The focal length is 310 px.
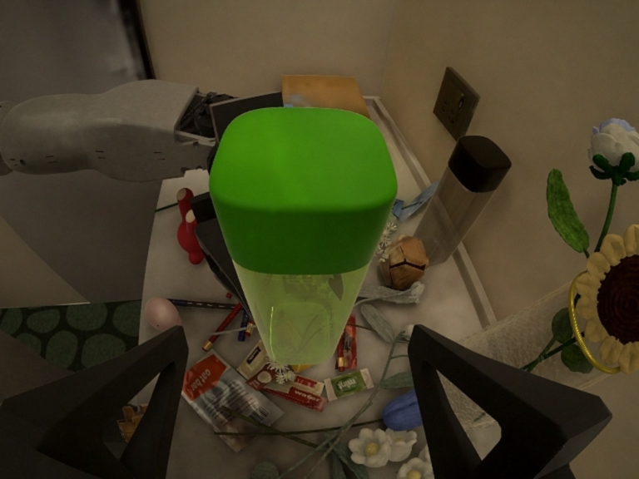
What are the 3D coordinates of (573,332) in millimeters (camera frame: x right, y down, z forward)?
(155, 57, 135)

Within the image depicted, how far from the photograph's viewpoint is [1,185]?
1.834 feet

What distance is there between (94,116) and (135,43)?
366 millimetres

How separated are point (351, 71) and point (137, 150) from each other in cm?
52.5

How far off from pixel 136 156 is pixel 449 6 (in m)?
0.48

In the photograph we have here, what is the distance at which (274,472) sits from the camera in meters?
0.25

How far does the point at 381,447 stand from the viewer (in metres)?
0.24

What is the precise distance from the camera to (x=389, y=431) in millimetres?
284

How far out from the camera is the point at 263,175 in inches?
3.33

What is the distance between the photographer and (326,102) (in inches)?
22.14

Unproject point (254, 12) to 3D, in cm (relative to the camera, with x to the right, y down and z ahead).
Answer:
(-12.6, -43.7, 46.7)

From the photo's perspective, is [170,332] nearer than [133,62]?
Yes

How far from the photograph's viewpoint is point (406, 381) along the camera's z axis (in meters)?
0.31

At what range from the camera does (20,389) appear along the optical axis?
0.23 metres

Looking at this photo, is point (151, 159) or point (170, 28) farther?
point (170, 28)

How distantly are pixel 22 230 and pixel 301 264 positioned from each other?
1.23m

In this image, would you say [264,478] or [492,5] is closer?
[264,478]
